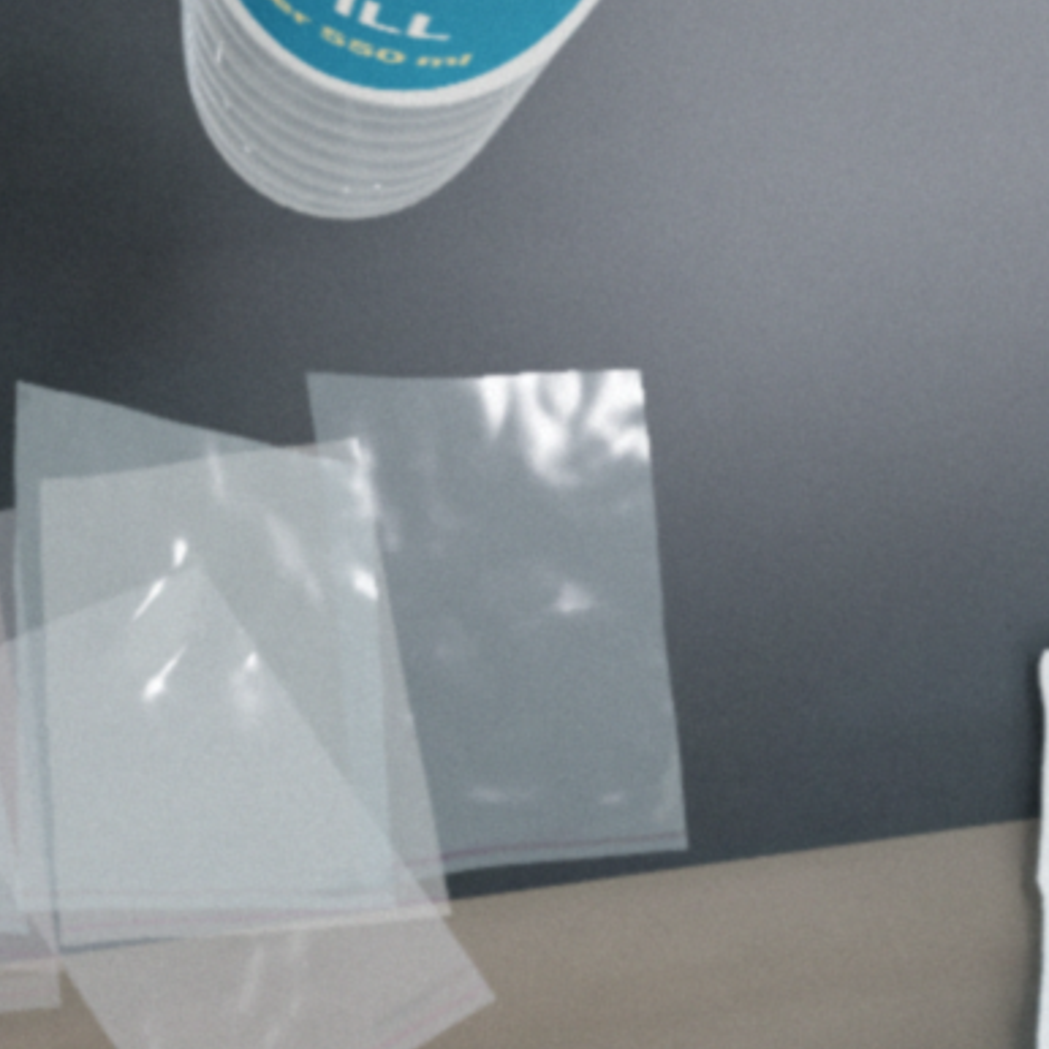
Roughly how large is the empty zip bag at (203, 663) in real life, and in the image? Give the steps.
Actual size ≈ 9.5 cm
Endpoints: (202, 429), (206, 907)
Size in pixels = √((206 − 202)² + (907 − 429)²) = 478 px
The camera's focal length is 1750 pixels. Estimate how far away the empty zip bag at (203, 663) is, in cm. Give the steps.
Distance = focal length × actual size ÷ size in pixels = 1750 × 9.5 ÷ 478 = 34.8 cm
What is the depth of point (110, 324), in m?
0.344
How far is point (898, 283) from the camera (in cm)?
35.9
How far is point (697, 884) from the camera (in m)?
0.371
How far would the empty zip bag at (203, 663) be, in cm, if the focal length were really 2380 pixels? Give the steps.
Distance = focal length × actual size ÷ size in pixels = 2380 × 9.5 ÷ 478 = 47.3 cm
